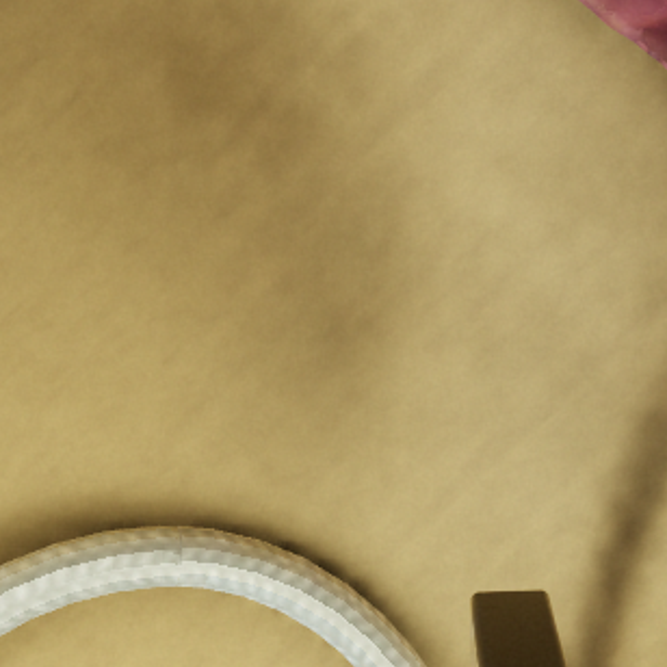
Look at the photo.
Operator: Determine the distance from pixel x=293, y=141 to pixel x=338, y=347. Give it in centimetres.
Robot: 2.3
Operator: the depth at pixel x=447, y=481? Give it in centimetres.
Robot: 20.4
Operator: Pixel x=338, y=347 — depth? Give it in centimetres.
Robot: 19.6
